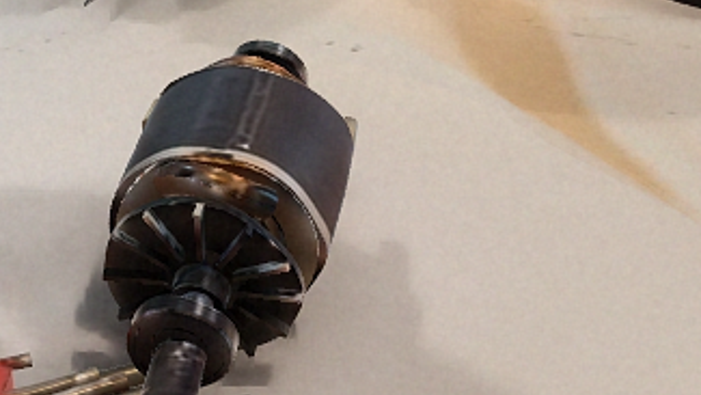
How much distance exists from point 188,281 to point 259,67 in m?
0.059

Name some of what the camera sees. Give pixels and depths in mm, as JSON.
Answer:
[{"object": "motor armature", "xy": [212, 251], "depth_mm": 260}]

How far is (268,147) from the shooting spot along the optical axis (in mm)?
269

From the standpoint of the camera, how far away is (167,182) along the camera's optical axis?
26.1 centimetres

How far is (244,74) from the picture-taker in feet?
0.942

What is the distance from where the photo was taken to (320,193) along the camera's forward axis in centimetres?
27.3

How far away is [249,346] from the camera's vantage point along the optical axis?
0.268m

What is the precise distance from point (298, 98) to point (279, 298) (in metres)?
0.044

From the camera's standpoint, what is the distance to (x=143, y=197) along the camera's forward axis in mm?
267

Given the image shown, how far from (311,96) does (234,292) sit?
46 mm

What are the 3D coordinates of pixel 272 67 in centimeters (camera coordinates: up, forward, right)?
(2.5, 29.7, -1.5)

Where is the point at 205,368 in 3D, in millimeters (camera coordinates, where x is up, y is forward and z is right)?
(-28, 246, -24)

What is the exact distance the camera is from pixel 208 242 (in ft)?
0.850

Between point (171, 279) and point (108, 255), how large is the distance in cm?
1.2

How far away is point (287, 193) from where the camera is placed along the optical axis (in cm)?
26.5
